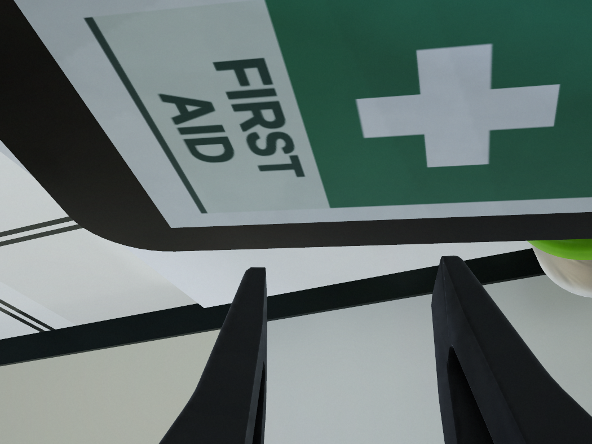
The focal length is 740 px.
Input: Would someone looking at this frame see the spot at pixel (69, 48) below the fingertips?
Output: No.
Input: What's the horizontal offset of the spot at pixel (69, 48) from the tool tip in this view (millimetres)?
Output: It comes to 60 millimetres left.
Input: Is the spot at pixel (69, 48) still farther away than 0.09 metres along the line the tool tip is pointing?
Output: No
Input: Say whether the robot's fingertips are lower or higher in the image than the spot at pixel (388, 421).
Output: The robot's fingertips are higher in the image.
